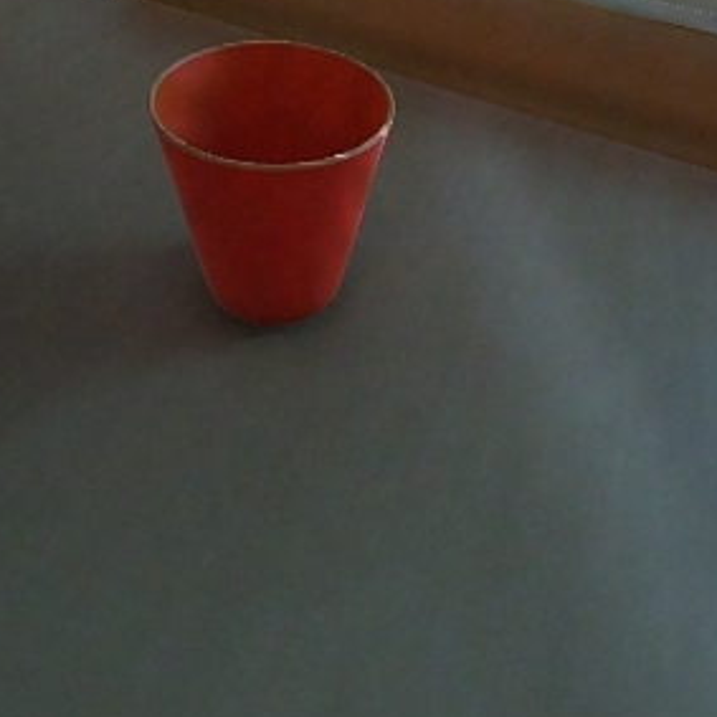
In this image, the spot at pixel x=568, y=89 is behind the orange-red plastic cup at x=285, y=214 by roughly 15.8 cm.
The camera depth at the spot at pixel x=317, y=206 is 17.4 cm.
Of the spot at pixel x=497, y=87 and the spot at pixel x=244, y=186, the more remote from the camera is the spot at pixel x=497, y=87.
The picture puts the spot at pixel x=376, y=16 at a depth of 34.1 cm.
